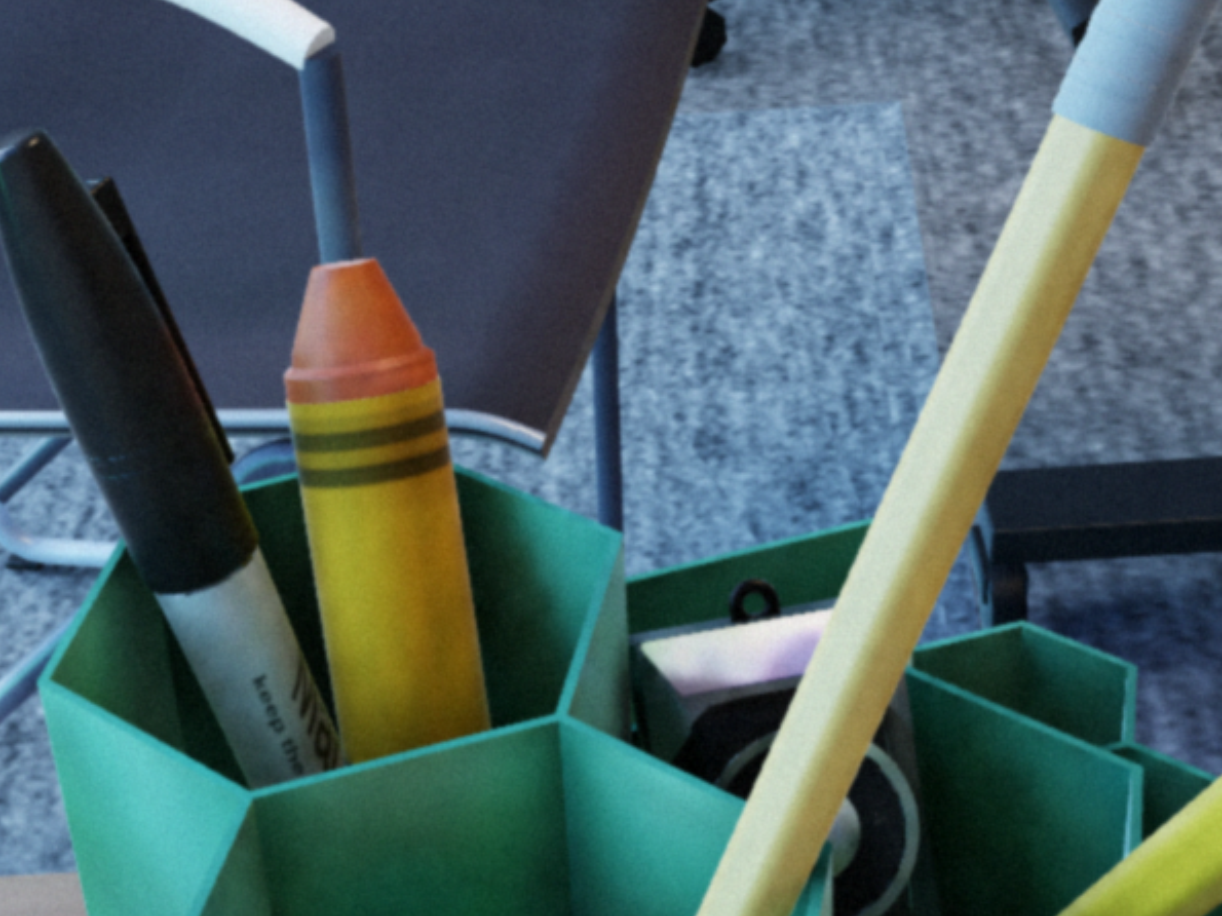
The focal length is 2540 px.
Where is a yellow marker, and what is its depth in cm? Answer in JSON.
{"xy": [348, 448], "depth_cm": 25.6}
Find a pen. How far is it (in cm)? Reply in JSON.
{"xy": [300, 738], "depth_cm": 26.9}
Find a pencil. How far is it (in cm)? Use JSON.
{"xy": [1155, 892], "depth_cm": 20.4}
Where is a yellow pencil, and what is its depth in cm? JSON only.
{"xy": [1099, 159], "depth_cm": 18.6}
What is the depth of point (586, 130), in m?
1.226
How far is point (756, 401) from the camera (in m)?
1.835
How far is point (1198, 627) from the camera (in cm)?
155.8
